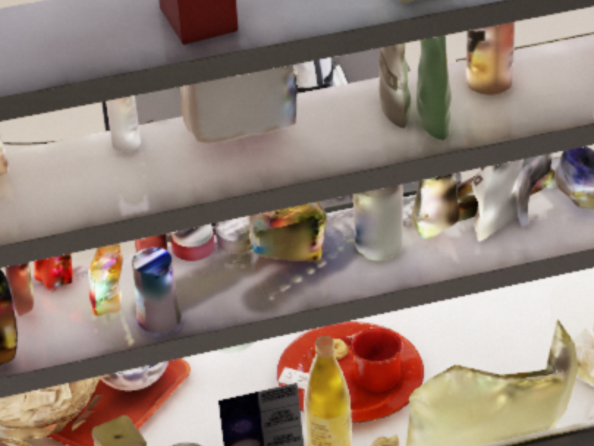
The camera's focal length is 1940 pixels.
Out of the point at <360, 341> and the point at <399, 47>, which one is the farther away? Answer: The farther one is the point at <360, 341>.
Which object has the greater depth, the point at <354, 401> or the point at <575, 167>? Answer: The farther one is the point at <354, 401>.
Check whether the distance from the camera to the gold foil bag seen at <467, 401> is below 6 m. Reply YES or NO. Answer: YES.
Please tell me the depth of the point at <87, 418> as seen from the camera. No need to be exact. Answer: The point at <87, 418> sits about 3.4 m away.
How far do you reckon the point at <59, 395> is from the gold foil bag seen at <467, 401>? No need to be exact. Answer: It comes to 0.7 m.
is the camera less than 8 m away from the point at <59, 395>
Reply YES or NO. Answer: YES.
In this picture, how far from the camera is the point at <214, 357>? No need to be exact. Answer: Looks like 3.5 m.
